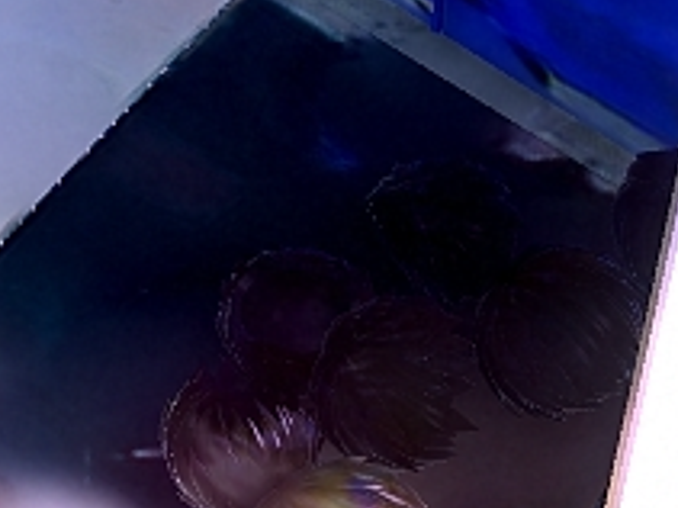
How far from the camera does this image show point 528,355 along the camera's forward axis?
5.323 ft

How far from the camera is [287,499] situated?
1571mm

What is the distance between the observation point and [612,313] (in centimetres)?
162.6

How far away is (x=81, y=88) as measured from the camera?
173.2 centimetres

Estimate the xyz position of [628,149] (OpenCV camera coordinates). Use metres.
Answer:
(0.109, -0.039, 1.738)

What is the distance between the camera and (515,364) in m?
1.628

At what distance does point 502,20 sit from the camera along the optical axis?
172.9 cm

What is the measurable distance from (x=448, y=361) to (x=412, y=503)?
0.056 m

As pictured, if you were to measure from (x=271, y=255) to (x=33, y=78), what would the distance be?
0.151 meters

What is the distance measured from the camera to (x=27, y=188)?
5.591 feet

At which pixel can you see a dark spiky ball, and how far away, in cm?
(383, 416), 159.8 cm

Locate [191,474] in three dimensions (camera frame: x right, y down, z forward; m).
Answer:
(-0.051, 0.077, 1.593)

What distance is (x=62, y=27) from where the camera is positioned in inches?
68.83
